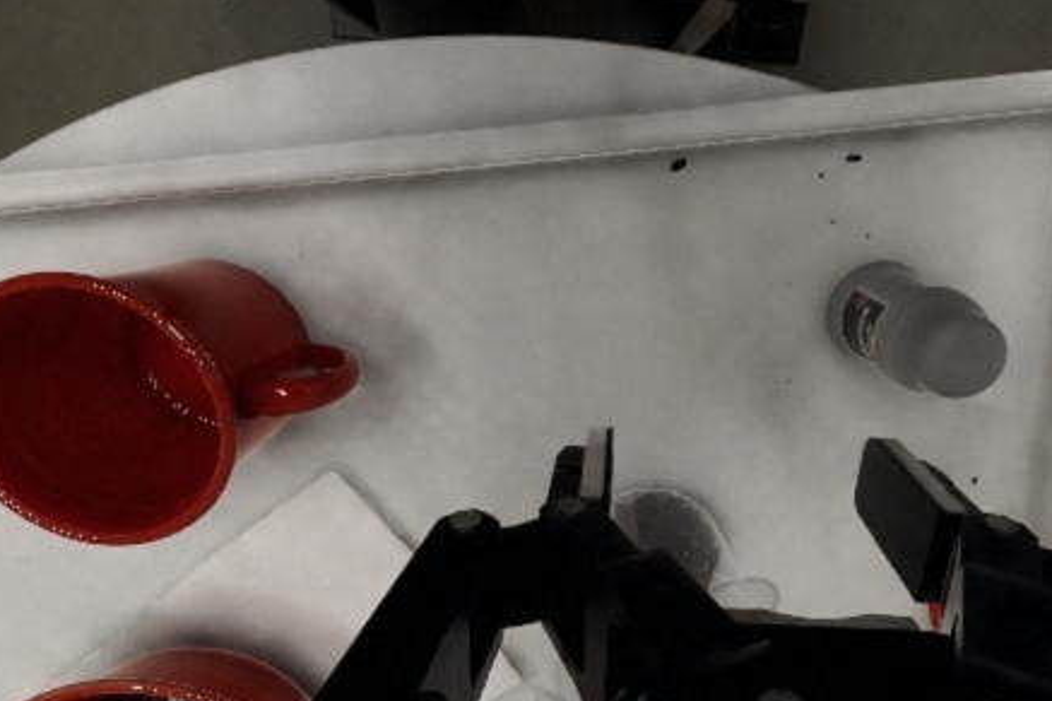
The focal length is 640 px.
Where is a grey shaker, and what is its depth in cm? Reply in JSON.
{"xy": [884, 326], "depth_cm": 22.5}
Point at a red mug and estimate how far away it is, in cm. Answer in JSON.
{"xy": [184, 391], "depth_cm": 28.0}
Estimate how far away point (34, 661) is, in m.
0.329
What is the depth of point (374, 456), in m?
0.293
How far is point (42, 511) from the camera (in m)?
0.211
